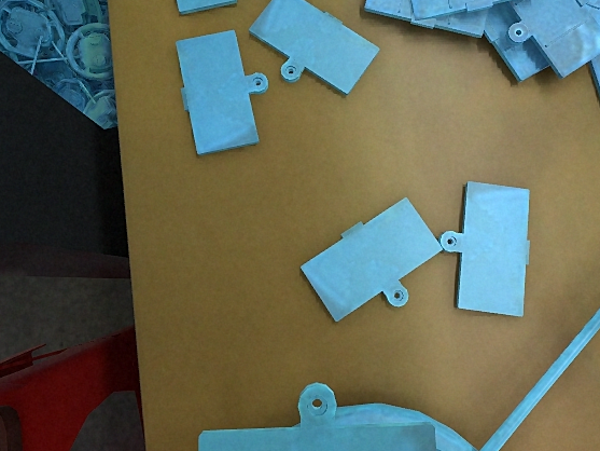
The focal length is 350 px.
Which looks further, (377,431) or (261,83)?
(261,83)

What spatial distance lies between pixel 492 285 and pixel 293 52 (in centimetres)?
12.8

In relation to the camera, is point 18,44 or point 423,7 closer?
point 423,7

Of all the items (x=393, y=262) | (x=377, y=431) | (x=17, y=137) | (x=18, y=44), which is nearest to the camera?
(x=377, y=431)

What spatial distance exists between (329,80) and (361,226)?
0.211 feet

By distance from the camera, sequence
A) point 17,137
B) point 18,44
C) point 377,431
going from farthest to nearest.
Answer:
1. point 18,44
2. point 17,137
3. point 377,431

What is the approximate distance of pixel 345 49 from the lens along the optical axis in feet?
0.501

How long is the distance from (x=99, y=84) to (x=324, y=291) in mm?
827

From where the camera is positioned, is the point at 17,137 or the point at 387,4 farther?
the point at 17,137

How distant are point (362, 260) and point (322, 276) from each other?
0.057 ft

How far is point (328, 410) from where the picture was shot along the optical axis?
0.247 feet

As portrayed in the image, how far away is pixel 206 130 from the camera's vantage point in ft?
0.486

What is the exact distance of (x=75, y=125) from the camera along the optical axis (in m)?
0.343

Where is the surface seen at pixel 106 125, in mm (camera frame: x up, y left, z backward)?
(175, 341, -635)

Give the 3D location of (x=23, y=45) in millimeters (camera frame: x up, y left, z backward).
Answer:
(332, 511, -679)

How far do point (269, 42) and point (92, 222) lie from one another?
0.276 meters

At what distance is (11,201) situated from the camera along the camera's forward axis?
25.2 centimetres

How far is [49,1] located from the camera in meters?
0.693

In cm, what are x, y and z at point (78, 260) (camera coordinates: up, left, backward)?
(-3.7, 23.0, -37.0)

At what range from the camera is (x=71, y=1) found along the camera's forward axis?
677 mm

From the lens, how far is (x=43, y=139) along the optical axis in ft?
0.969

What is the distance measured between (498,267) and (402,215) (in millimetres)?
43

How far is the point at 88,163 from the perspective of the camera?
354 mm
